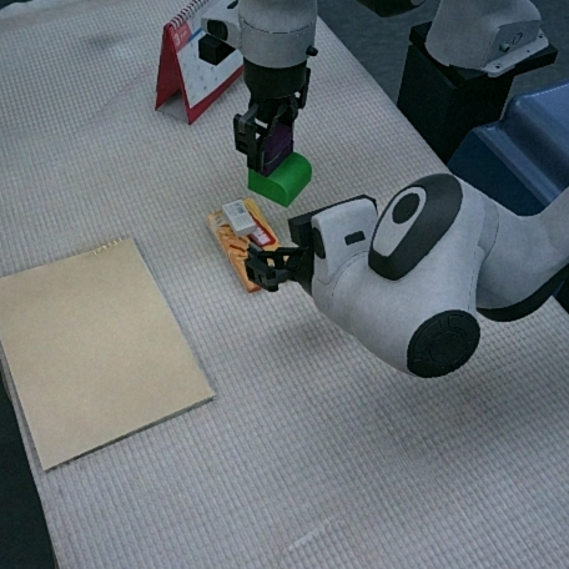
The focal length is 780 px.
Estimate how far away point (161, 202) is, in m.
1.167
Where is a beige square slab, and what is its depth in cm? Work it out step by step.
Position in the image: (92, 311)
Opposite edges: (12, 377), (176, 322)
Size in pixels = sqrt((176 - 12)^2 + (377 - 322)^2) = 173 px
True size: about 21.5 cm
Depth = focal length * true size / size in pixels = 780 * 21.5 / 173 = 96.9 cm
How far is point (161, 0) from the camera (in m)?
1.495
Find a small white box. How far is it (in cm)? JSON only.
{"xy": [241, 217], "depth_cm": 110.5}
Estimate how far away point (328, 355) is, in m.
1.007
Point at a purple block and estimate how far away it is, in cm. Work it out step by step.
Position in the image: (283, 134)
Opposite edges: (264, 176), (289, 127)
Size in pixels = sqrt((289 - 264)^2 + (176 - 127)^2) = 55 px
True size: about 7.2 cm
Depth = focal length * true size / size in pixels = 780 * 7.2 / 55 = 102.1 cm
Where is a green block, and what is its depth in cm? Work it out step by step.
Position in the image: (282, 187)
Opposite edges: (268, 198), (289, 154)
Size in pixels = sqrt((289 - 268)^2 + (198 - 154)^2) = 49 px
True size: about 6.4 cm
Depth = focal length * true size / size in pixels = 780 * 6.4 / 49 = 101.9 cm
